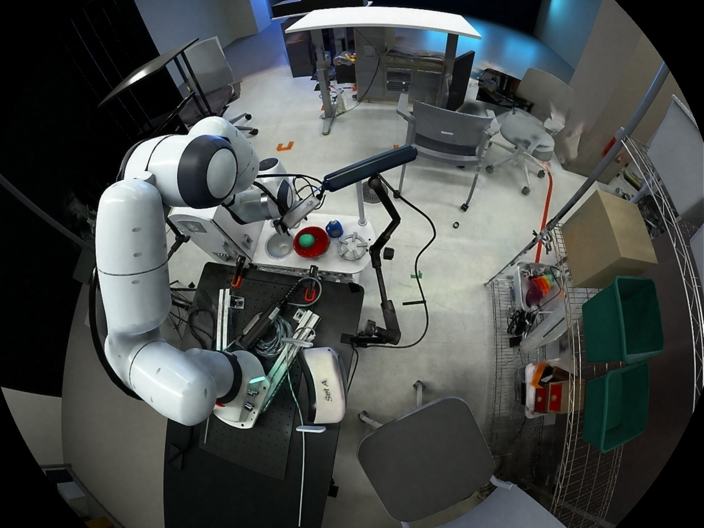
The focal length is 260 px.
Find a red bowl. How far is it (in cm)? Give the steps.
Pixel: (314, 249)
Opposite edges: (298, 254), (323, 229)
Size in pixels = sqrt((323 - 298)^2 + (254 - 229)^2) = 35 px
True size: about 15.8 cm
Distance = focal length * true size / size in pixels = 260 * 15.8 / 35 = 117.4 cm
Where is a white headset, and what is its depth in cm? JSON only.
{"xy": [325, 389], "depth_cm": 54.6}
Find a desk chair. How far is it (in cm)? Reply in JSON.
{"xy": [411, 460], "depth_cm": 72.1}
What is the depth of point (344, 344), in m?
0.70
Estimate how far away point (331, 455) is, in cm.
57.5
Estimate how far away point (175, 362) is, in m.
0.29
